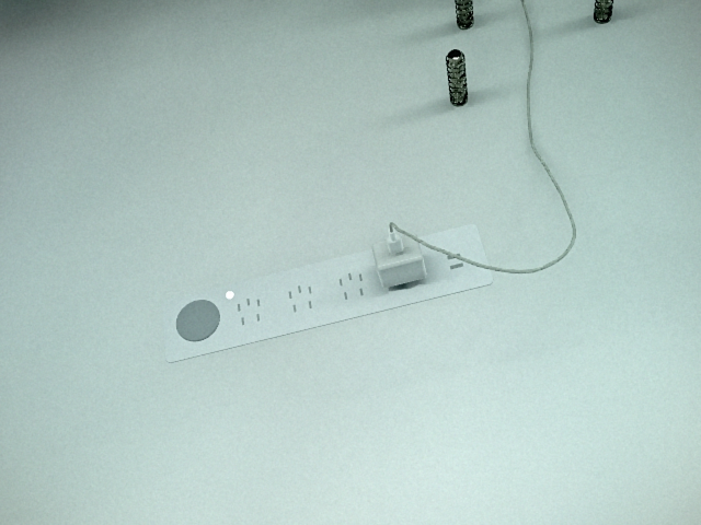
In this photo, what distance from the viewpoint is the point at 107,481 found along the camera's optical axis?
0.590 m

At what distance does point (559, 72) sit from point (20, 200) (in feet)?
1.659

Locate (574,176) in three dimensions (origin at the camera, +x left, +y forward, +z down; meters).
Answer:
(-0.182, 0.644, -0.070)

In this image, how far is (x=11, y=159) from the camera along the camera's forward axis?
76.8cm

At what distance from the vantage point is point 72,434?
614 mm

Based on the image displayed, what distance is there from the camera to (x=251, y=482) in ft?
1.871

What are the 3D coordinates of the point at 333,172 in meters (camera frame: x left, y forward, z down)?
(0.015, 0.690, -0.079)

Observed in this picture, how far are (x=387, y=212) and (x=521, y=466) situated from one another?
0.233m

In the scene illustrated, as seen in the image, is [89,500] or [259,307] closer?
[89,500]

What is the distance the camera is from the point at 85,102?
2.582 ft

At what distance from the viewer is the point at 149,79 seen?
78.6 centimetres

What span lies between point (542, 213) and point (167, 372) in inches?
12.74

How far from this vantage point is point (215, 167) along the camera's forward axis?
717 millimetres

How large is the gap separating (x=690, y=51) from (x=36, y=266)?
1.966 feet

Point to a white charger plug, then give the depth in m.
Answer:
(392, 260), 0.597 m

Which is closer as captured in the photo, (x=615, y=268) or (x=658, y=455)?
(x=658, y=455)

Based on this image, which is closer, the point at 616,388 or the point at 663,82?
the point at 616,388

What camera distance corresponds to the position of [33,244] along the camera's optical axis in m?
0.712
